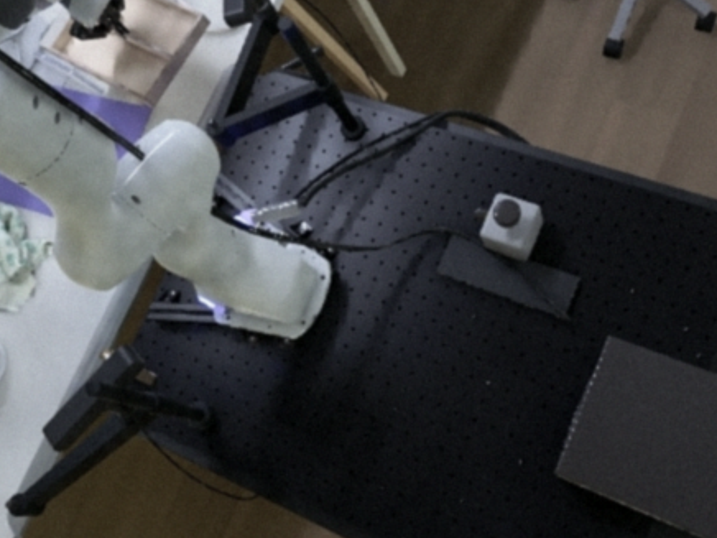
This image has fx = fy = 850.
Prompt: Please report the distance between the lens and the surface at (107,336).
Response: From the look of it, the surface at (107,336) is 1.55m from the camera.

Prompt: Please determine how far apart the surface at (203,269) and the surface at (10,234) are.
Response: The surface at (203,269) and the surface at (10,234) are 0.63m apart.

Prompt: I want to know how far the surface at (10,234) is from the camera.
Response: The surface at (10,234) sits 1.66m from the camera.

